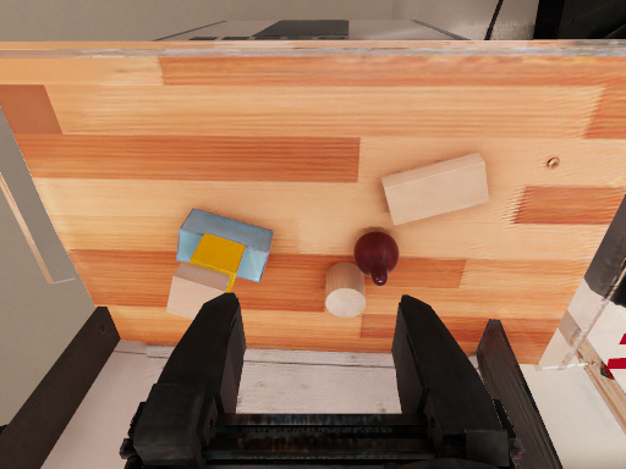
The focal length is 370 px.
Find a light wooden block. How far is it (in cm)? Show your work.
Position in the image: (402, 197)
Opposite edges: (386, 201), (486, 176)
Size in pixels = √((486 − 386)² + (201 − 176)²) = 103 px
Physical size ≈ 6.1 cm
Distance from the camera = focal length × physical size ÷ size in pixels = 370 × 6.1 ÷ 103 = 21.9 cm
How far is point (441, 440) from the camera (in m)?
0.09
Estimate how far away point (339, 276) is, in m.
0.27
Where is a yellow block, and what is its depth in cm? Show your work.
Position in the image: (218, 255)
Opposite edges: (193, 254), (238, 269)
Size in pixels = √((238 − 193)² + (269 − 254)²) = 47 px
Physical size ≈ 2.8 cm
Distance from the camera = focal length × physical size ÷ size in pixels = 370 × 2.8 ÷ 47 = 22.0 cm
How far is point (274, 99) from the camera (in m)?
0.22
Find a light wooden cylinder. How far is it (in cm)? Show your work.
Position in the image: (352, 299)
Opposite edges: (346, 262), (346, 317)
Size in pixels = 317 − 262 = 55 px
Physical size ≈ 4.0 cm
Distance from the camera = focal length × physical size ÷ size in pixels = 370 × 4.0 ÷ 55 = 26.9 cm
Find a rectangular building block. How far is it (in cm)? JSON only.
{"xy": [248, 263], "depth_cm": 25.3}
